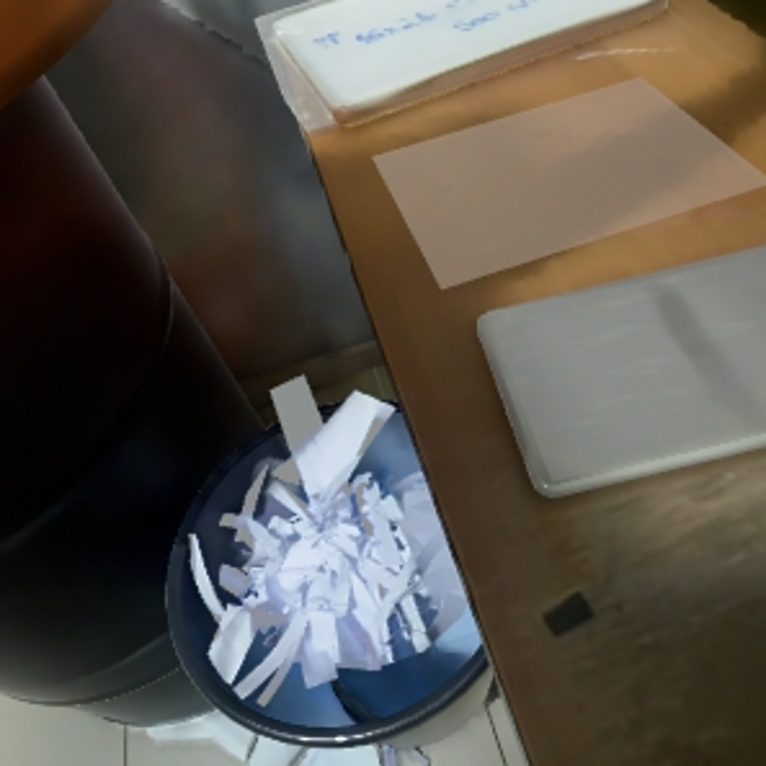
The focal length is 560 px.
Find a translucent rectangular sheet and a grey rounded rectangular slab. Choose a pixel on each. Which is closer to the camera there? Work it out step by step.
Translucent rectangular sheet: pixel (548, 194), depth: about 32.8 cm
Grey rounded rectangular slab: pixel (741, 359), depth: about 24.0 cm
Comparison: 24.0 < 32.8
Answer: grey rounded rectangular slab
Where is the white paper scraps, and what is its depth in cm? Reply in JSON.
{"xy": [390, 560], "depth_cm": 62.7}
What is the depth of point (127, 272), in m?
0.55
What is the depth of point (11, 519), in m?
0.48
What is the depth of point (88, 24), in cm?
32.9
